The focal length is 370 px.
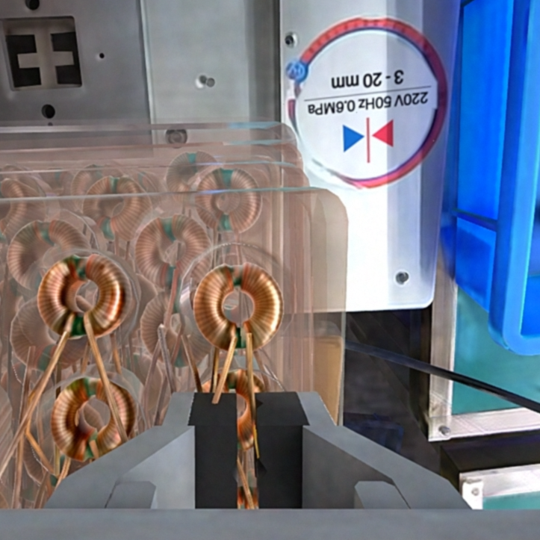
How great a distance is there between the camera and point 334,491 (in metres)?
0.067

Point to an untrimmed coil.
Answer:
[271, 300]

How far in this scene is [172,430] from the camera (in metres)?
0.068

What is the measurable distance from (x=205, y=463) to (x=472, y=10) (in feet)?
0.995

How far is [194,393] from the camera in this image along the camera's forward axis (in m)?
0.086

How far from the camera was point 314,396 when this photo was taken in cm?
8.5

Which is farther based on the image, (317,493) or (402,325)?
(402,325)

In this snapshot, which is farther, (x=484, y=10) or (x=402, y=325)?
(x=402, y=325)

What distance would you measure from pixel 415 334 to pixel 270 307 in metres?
0.315

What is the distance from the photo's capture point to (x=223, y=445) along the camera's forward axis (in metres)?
0.072

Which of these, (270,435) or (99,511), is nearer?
(99,511)

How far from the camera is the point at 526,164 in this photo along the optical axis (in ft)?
0.692

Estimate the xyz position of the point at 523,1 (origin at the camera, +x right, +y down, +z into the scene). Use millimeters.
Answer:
(123, -133, 188)

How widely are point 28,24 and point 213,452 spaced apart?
10.72 inches

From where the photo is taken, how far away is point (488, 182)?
0.254m

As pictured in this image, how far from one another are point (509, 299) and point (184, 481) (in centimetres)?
22.8

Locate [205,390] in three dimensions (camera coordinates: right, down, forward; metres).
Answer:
(-0.017, 0.030, 0.095)

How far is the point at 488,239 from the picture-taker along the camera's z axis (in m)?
0.263
